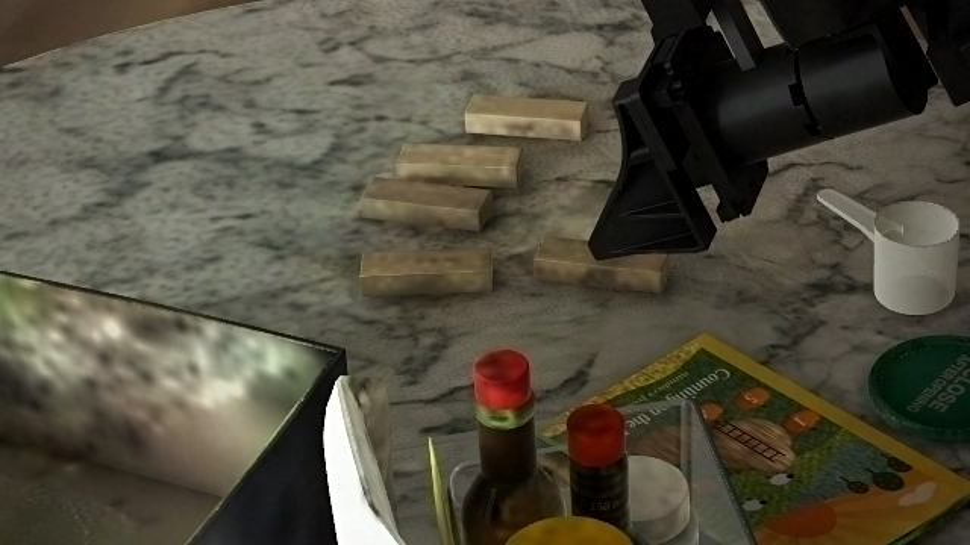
1. From where this photo was taken, how far away is the measuring spoon?
1.35 m.
2. Longest visible extent of the wooden block at pixel (x=387, y=191)?
0.08 m.
3. Give me the depth of the wooden block at pixel (x=387, y=191).
1.49 m.
